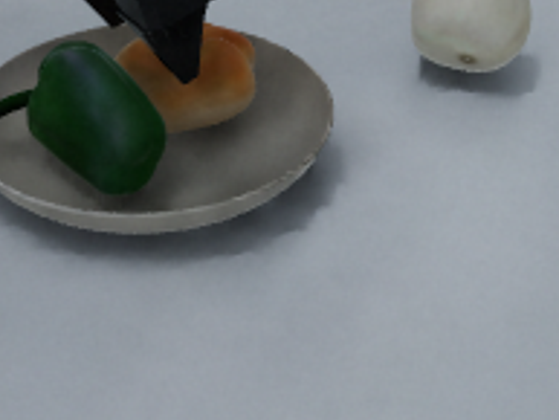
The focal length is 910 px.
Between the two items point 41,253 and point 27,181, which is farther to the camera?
point 27,181

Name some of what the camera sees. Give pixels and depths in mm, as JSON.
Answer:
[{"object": "white pear", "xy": [464, 21], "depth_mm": 591}]

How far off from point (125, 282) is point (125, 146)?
0.07m

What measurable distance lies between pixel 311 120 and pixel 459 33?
11.4 cm

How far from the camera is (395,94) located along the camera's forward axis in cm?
62.0

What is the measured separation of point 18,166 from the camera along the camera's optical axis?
1.732 feet

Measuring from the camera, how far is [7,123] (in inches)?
22.06

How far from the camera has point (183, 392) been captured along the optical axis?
0.41 m

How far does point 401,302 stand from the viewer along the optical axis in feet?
1.51

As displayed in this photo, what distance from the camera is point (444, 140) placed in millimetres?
577

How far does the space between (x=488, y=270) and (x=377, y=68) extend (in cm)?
21.2

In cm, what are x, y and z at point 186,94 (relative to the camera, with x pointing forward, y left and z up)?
(54.3, 5.6, 7.0)

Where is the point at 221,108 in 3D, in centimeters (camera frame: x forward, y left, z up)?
(55.4, 3.5, 6.2)

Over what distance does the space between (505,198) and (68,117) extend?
0.805 feet

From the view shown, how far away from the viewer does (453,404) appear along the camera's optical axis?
0.41m

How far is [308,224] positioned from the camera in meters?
0.51
